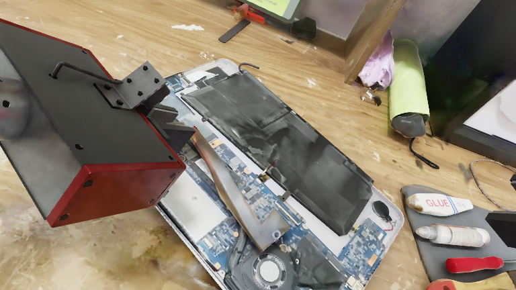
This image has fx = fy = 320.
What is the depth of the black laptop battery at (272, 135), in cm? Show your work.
Real size ≈ 25.4 cm
Edges: (217, 81), (356, 219)
Apparent size = sqrt((356 - 217)^2 + (219 - 81)^2) = 196 px
Distance from the camera = focal length * real size / apparent size = 320 * 25.4 / 196 = 41.5 cm
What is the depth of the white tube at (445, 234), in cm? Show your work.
Real size ≈ 9.5 cm
Edges: (415, 231), (489, 239)
Apparent size = sqrt((489 - 415)^2 + (239 - 231)^2) = 74 px
Distance from the camera = focal length * real size / apparent size = 320 * 9.5 / 74 = 41.1 cm
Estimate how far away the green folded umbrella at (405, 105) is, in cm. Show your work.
Real size ≈ 6.1 cm
Edges: (389, 108), (427, 102)
Apparent size = sqrt((427 - 389)^2 + (108 - 102)^2) = 38 px
Distance from the camera = focal length * real size / apparent size = 320 * 6.1 / 38 = 51.4 cm
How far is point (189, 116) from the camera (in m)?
0.391
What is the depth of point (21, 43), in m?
0.212
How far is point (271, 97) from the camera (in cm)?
44.9
